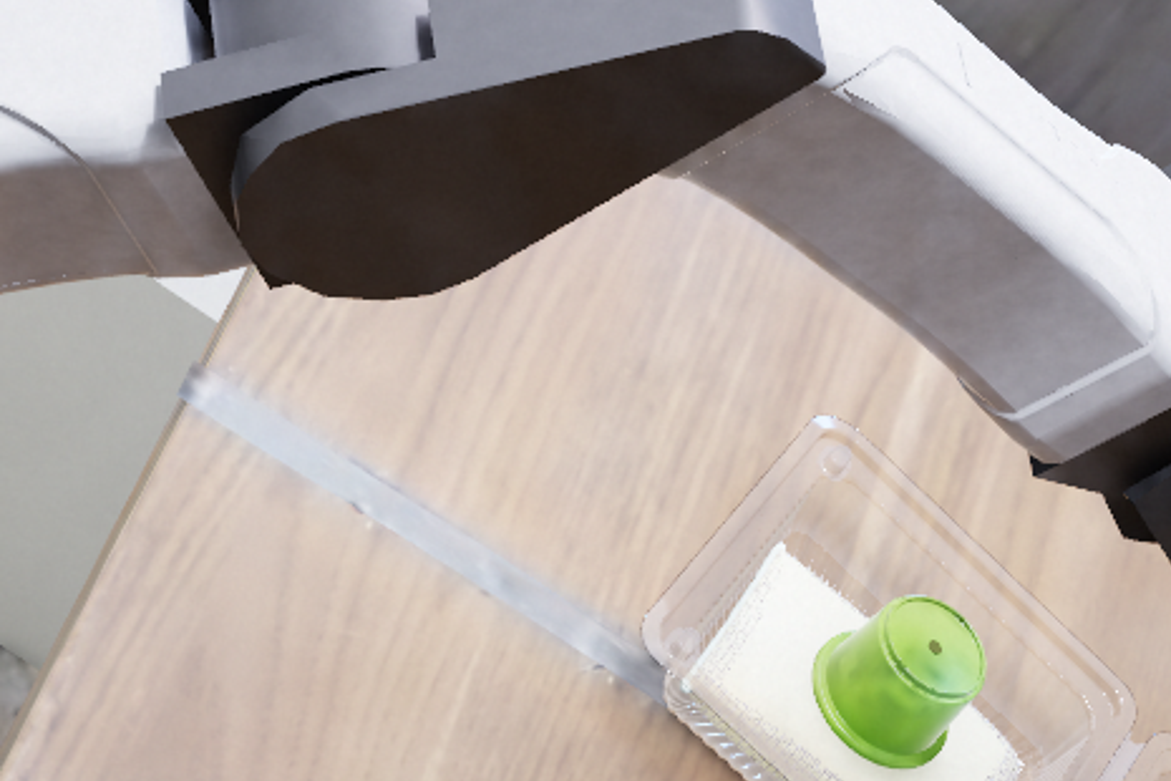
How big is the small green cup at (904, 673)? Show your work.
Physical size ≈ 5.5 cm
Edges: (838, 740), (961, 617)
Size in pixels = sqrt((961 - 838)^2 + (740 - 617)^2) = 174 px
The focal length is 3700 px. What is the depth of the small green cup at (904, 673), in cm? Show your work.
Depth = focal length * physical size / size in pixels = 3700 * 5.5 / 174 = 117.0 cm
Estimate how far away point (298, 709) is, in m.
1.076
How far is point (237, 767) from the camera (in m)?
1.054
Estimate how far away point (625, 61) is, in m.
0.735
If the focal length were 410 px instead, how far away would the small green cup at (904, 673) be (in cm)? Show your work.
Depth = focal length * physical size / size in pixels = 410 * 5.5 / 174 = 13.0 cm
